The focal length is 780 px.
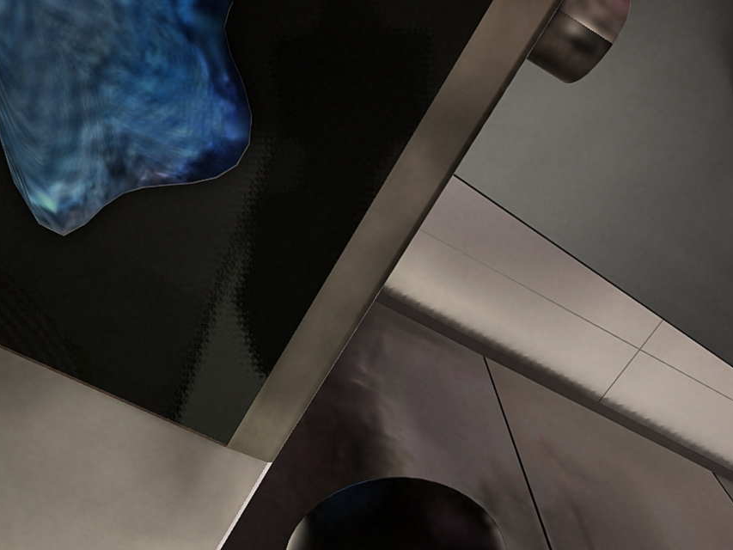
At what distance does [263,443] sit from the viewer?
303 millimetres

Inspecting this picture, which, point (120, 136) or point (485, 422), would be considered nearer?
point (120, 136)

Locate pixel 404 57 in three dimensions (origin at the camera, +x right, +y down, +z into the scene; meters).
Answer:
(0.012, -0.069, 0.248)

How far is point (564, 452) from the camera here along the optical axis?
93.3 centimetres

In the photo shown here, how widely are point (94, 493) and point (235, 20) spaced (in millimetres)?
192

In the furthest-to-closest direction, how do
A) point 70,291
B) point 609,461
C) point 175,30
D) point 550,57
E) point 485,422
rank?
1. point 609,461
2. point 485,422
3. point 550,57
4. point 70,291
5. point 175,30

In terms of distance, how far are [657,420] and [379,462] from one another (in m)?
0.707

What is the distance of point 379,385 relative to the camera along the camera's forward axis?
831mm

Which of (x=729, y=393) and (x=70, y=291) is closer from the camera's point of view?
(x=70, y=291)

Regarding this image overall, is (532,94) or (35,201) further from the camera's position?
(532,94)

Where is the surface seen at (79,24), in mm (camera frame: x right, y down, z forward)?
(-82, -72, 226)

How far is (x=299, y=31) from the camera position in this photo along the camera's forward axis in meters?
0.244

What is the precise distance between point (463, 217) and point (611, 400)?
0.391m

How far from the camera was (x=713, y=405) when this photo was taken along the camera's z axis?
1.231m

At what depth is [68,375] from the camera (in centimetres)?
28.8

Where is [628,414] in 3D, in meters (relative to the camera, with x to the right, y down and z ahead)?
(0.415, 0.221, 1.234)

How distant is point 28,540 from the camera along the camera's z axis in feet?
1.050

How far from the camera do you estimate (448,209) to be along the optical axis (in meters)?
1.095

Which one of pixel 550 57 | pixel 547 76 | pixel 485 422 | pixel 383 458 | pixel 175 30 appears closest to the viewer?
pixel 175 30

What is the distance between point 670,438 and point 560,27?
111.2cm

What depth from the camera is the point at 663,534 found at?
880 millimetres

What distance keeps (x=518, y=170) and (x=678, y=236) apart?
0.644ft

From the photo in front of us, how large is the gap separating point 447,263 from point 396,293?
0.283 ft
